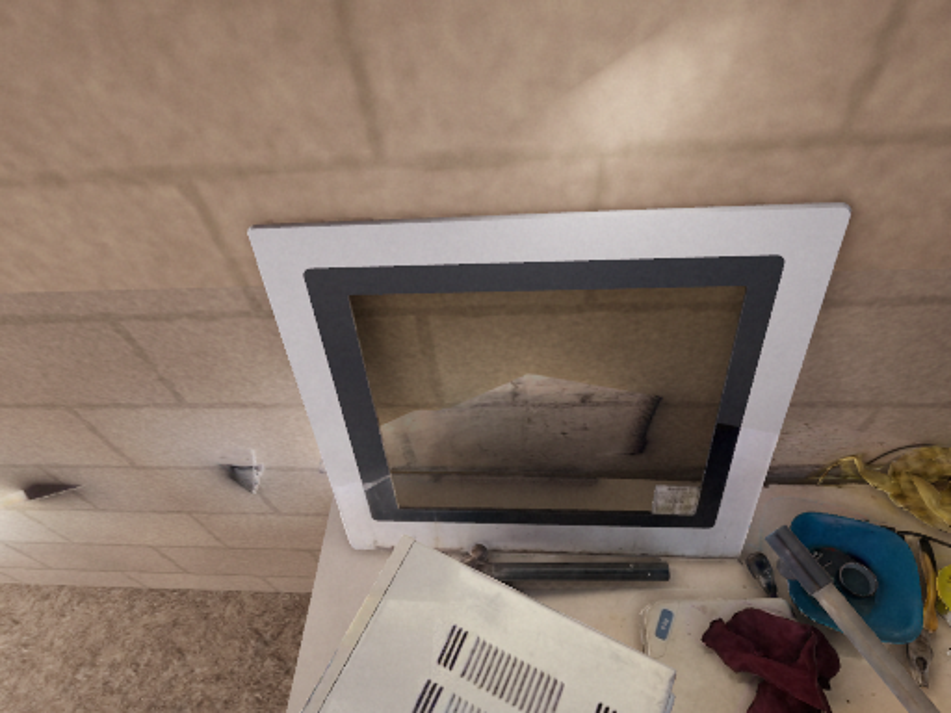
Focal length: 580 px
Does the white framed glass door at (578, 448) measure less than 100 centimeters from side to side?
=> yes
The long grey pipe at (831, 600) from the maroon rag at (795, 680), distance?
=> 22.1 centimeters
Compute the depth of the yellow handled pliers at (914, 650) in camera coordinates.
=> 77.8 centimeters
